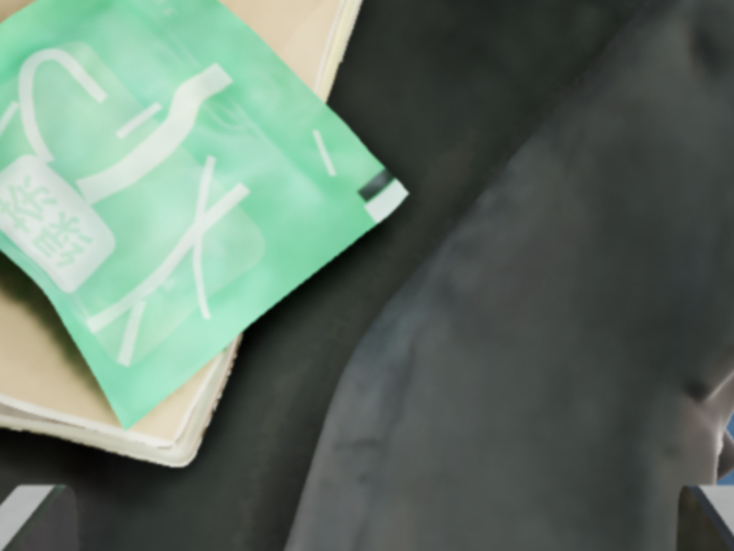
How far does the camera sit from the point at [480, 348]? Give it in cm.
24.3 cm
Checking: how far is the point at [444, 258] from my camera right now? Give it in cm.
24.8 cm
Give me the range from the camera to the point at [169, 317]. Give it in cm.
25.8 cm
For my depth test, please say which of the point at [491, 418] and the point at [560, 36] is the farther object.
The point at [560, 36]
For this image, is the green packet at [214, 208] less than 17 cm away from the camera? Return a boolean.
False
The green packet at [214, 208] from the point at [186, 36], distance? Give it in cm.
4.7 cm
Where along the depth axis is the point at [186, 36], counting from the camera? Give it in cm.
27.8 cm
